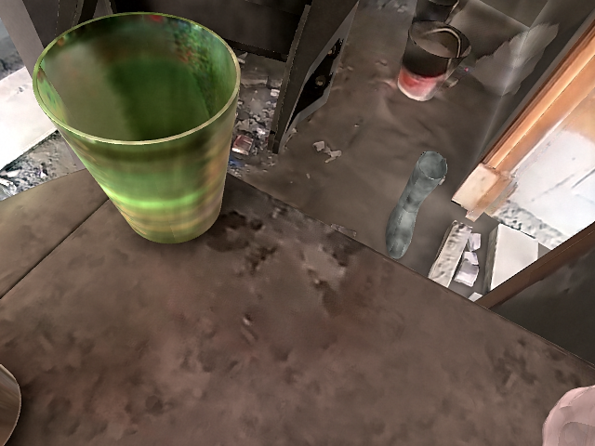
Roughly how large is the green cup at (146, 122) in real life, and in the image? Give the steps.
Actual span: about 6.6 cm
Edges: (86, 168), (235, 55)
Span in pixels = sqrt((235 - 86)^2 + (168 - 55)^2) = 187 px
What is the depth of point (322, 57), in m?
0.182
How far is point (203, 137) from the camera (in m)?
0.127
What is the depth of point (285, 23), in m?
0.210
